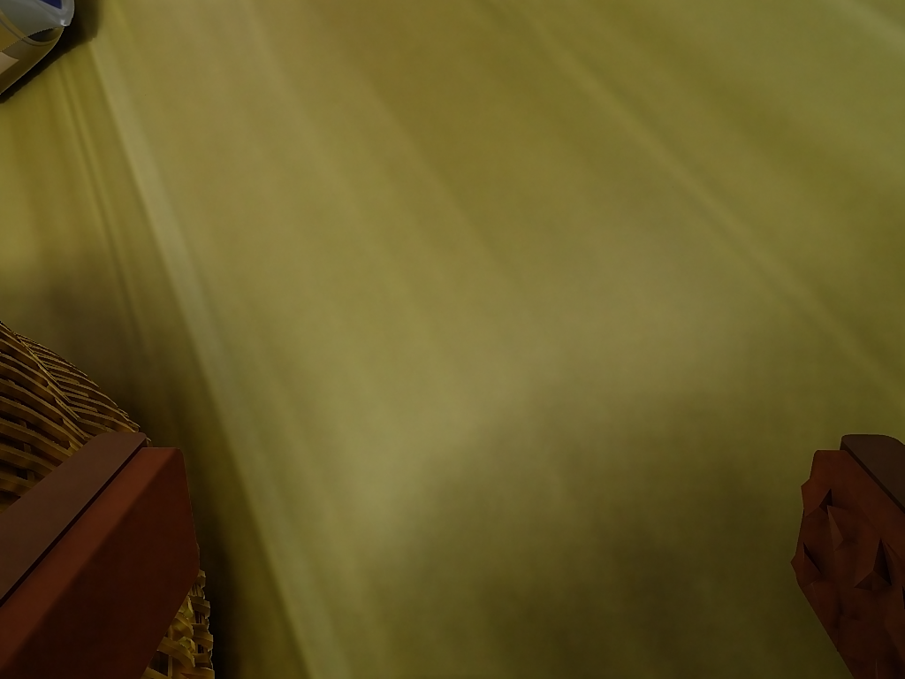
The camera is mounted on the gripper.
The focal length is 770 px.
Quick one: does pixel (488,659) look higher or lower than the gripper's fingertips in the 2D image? lower
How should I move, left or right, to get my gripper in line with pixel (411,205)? left
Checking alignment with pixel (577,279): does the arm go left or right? right
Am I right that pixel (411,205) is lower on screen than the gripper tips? no
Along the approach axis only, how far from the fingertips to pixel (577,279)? around 10.1cm
